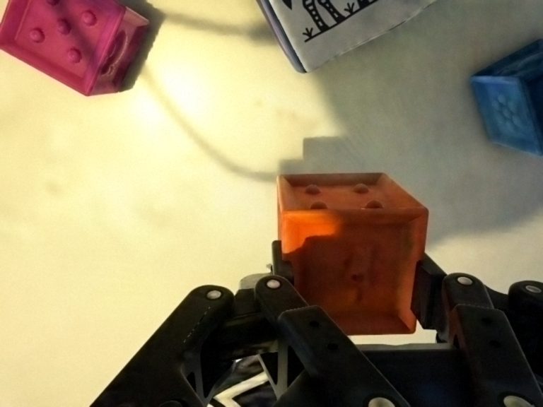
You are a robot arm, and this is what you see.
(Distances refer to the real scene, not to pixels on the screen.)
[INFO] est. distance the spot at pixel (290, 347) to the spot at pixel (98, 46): 20 centimeters.
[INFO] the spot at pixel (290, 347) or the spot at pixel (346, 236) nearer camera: The spot at pixel (290, 347).
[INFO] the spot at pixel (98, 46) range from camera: 21 centimeters.
